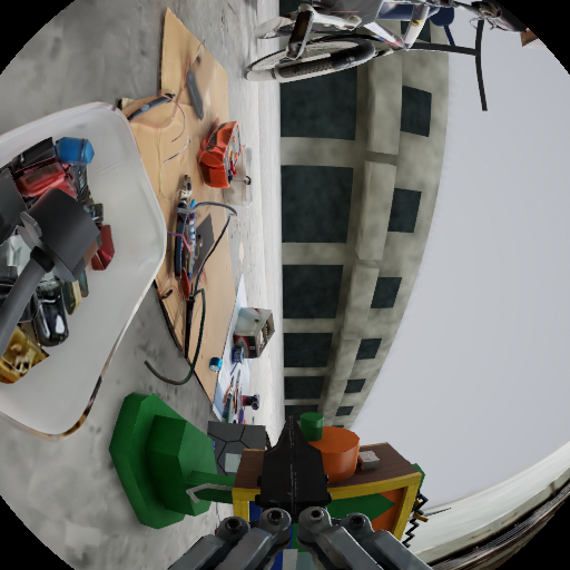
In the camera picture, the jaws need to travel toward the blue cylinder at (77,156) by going up.
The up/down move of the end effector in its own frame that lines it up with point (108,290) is 65 millimeters up.
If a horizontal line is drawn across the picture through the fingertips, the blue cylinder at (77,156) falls above it.
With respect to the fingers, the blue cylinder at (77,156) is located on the left.
